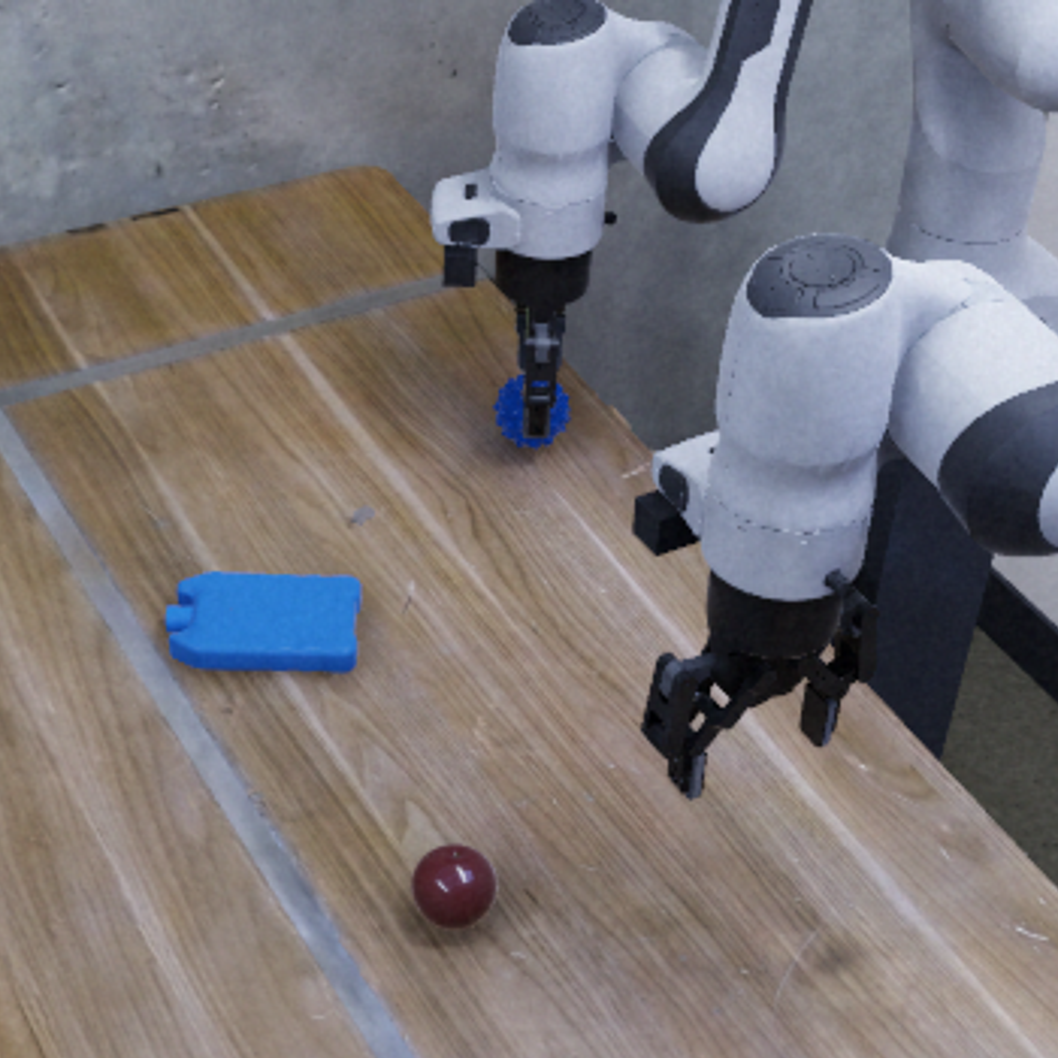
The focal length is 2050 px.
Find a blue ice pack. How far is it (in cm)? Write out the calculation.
Pixel: (294, 639)
Opposite edges: (166, 619), (353, 624)
Apparent size = sqrt((353 - 166)**2 + (624 - 619)**2) = 187 px
Real size ~ 13.6 cm
Distance = focal length * real size / apparent size = 2050 * 13.6 / 187 = 149.1 cm
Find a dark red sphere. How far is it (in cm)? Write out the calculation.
Pixel: (436, 881)
Opposite edges: (423, 917), (484, 855)
Apparent size = sqrt((484 - 423)**2 + (917 - 855)**2) = 87 px
Real size ~ 5.5 cm
Distance = focal length * real size / apparent size = 2050 * 5.5 / 87 = 129.6 cm
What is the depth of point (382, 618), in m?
1.538
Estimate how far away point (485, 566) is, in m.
1.589
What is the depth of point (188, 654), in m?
1.475
